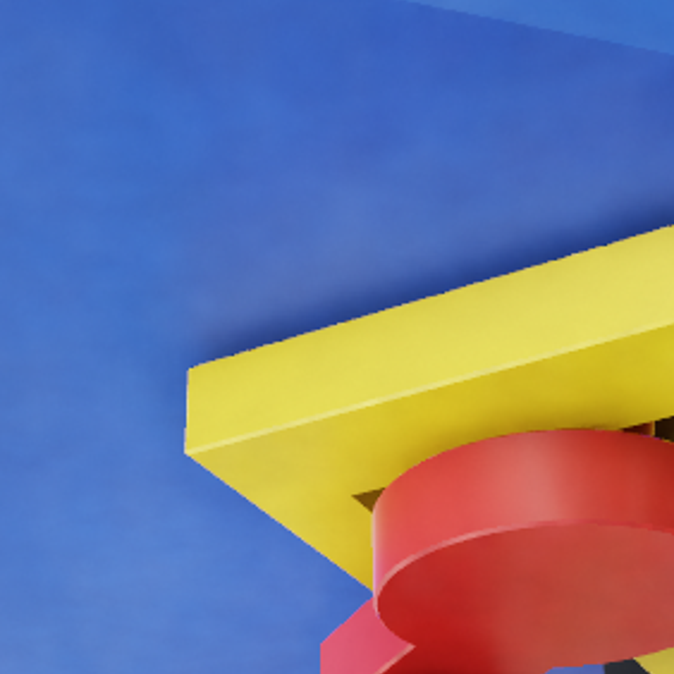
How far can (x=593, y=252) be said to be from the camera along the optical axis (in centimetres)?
12.7

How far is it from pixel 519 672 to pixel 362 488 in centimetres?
2.5

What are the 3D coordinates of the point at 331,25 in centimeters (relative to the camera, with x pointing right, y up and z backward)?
(0.0, 1.9, -10.9)

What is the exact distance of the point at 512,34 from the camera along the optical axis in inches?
4.31

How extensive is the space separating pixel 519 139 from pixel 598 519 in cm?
2.9

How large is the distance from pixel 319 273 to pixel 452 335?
0.011 metres

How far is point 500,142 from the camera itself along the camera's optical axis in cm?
11.9

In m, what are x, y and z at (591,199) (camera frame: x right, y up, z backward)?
(0.018, 0.010, -0.124)

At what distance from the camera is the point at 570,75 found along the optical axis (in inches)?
4.44

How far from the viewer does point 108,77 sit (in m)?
0.113

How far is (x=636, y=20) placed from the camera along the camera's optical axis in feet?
0.367

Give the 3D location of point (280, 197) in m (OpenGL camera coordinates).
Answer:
(-0.004, 0.010, -0.124)

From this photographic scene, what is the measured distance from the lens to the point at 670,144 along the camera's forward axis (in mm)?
119

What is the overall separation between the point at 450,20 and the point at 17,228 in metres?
0.037

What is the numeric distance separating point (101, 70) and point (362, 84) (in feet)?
0.054

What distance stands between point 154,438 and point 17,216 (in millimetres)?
34

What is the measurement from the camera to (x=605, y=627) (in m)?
0.145

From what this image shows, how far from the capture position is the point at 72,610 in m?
0.188
